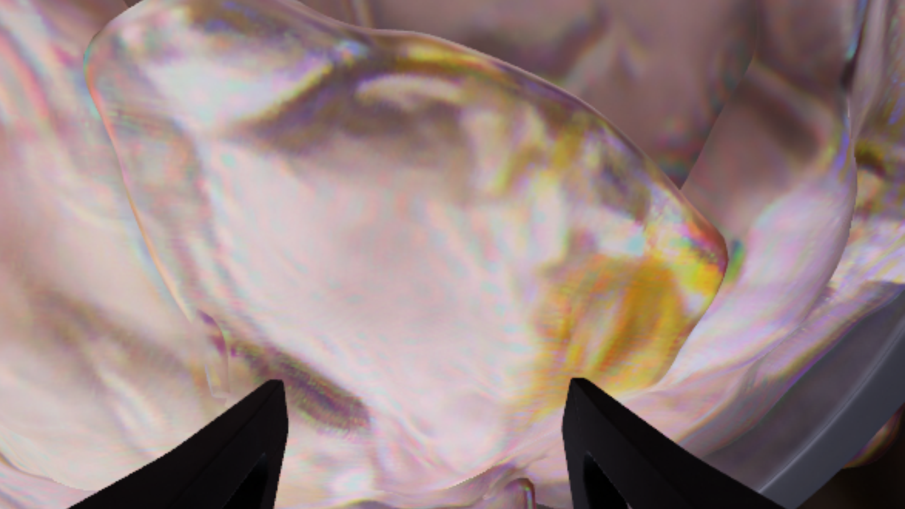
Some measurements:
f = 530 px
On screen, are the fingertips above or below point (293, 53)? below
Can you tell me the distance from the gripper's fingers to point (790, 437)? 13.1 centimeters
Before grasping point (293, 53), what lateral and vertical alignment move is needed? 2.4 centimeters left, 6.7 centimeters up
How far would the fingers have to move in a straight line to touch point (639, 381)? 4.9 centimeters
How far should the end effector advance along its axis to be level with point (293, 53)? 1.5 centimeters
